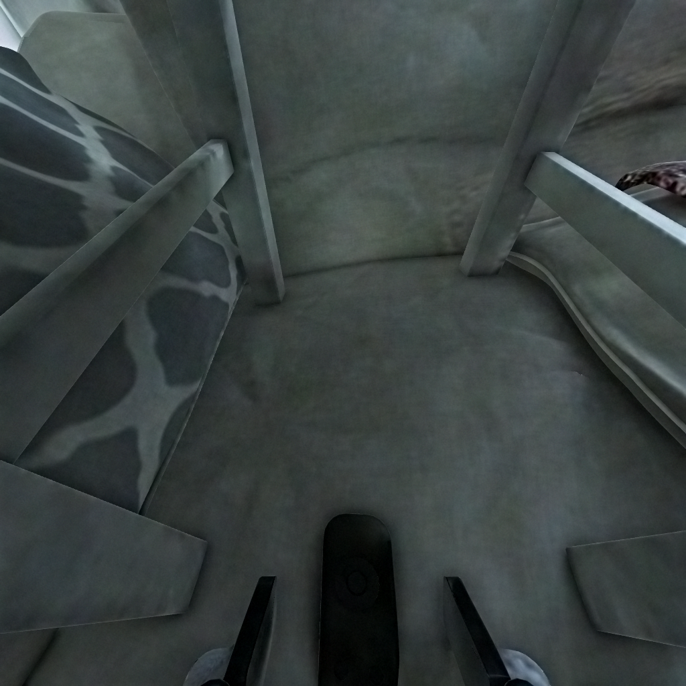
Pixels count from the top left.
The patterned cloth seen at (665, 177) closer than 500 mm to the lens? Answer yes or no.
Yes
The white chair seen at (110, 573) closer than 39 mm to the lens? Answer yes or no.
No
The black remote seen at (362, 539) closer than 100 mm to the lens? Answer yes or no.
No
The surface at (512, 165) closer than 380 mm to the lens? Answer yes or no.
Yes
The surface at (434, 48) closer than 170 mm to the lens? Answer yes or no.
No
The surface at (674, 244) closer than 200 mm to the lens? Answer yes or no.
Yes
